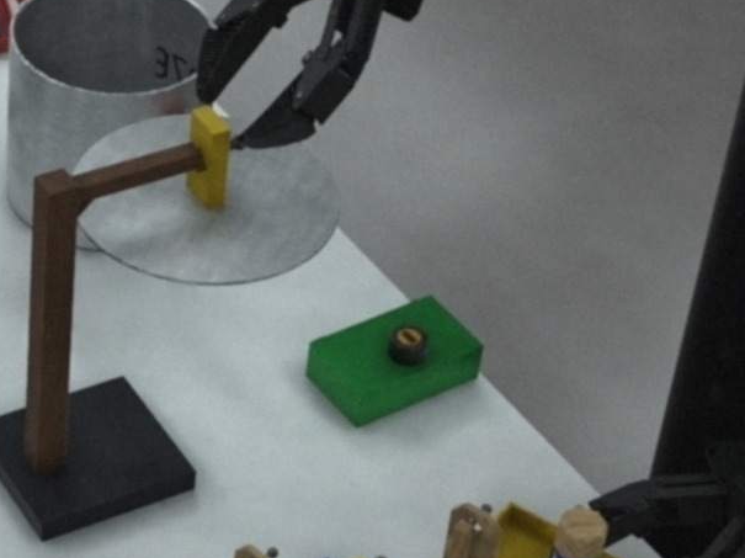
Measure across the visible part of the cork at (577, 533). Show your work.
Real size: about 3.0 cm
Opposite edges: (558, 528), (604, 542)
Apparent size = sqrt((604 - 558)^2 + (542 - 528)^2) = 48 px
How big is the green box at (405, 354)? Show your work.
Real size: about 11.8 cm
Opposite edges: (320, 390), (466, 329)
Apparent size = sqrt((466 - 320)^2 + (390 - 329)^2) = 158 px
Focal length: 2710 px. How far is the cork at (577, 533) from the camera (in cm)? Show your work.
Depth = focal length * real size / apparent size = 2710 * 3.0 / 48 = 169.4 cm
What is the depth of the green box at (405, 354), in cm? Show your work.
Depth = focal length * real size / apparent size = 2710 * 11.8 / 158 = 202.4 cm
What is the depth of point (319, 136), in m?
3.45
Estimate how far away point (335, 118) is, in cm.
348.5
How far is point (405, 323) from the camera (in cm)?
199.9
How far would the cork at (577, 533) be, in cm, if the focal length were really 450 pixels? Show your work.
Depth = focal length * real size / apparent size = 450 * 3.0 / 48 = 28.1 cm
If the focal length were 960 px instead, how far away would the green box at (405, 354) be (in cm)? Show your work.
Depth = focal length * real size / apparent size = 960 * 11.8 / 158 = 71.7 cm
